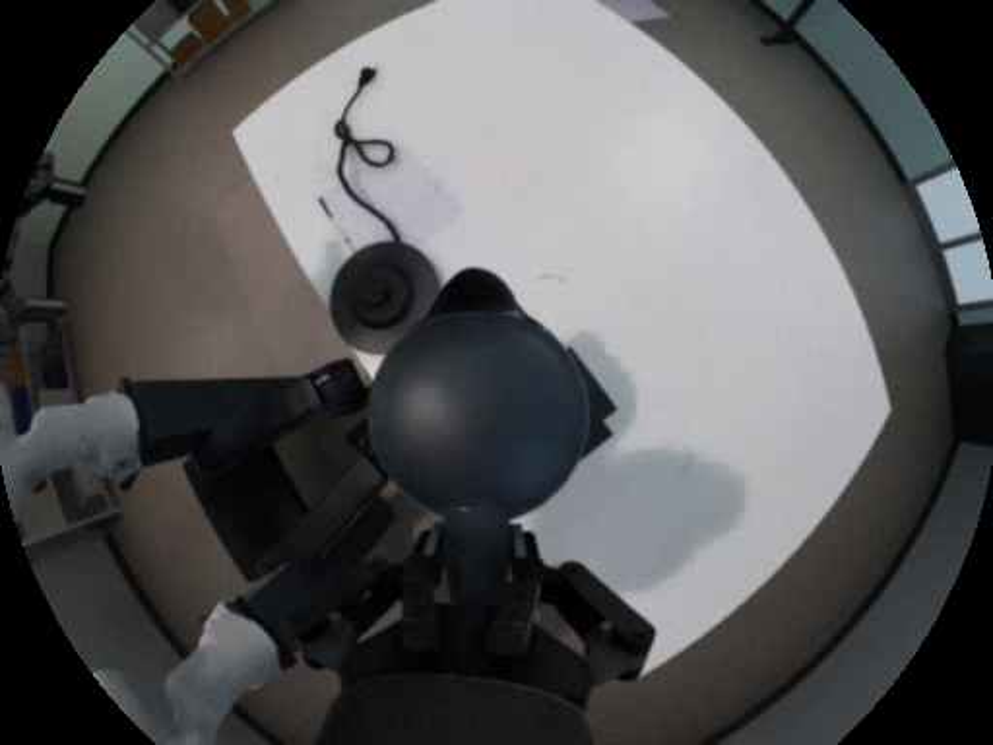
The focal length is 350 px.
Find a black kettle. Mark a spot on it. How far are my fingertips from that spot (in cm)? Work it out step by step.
Where the fingertips would meet: at (477, 541), depth ~ 18.0 cm
Black kettle: at (468, 456), depth ~ 15.8 cm
Ahead = object depth - fingertip depth = 15.8 - 18.0 = -2.2 cm
Right of the fingertips ~ -0.3 cm
Down from the fingertips ~ -5.6 cm
Straight-line distance = sqrt(ahead**2 + right**2 + down**2) = sqrt((-2.2)**2 + (-0.3)**2 + (-5.6)**2) = 6.0 cm
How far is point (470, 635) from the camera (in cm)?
9.6
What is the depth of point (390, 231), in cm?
41.0
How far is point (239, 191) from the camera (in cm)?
119.9
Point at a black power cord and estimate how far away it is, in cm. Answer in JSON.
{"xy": [348, 138], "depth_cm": 40.9}
